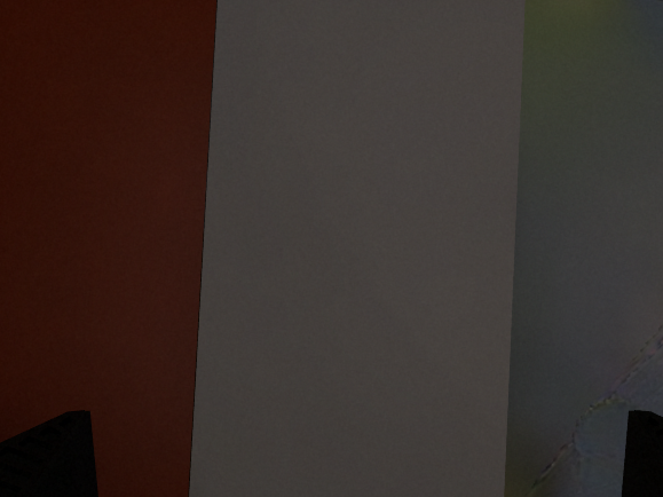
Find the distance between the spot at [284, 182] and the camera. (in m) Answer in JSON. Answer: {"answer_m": 0.277}
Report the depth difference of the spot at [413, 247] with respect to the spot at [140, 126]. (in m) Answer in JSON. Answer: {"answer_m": -0.148}
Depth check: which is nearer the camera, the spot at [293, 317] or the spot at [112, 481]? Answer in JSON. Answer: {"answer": "spot at [293, 317]"}
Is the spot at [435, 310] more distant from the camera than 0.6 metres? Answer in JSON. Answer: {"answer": false}
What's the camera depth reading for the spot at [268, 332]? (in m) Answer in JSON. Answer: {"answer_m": 0.271}
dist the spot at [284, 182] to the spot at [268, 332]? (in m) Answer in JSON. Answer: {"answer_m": 0.044}
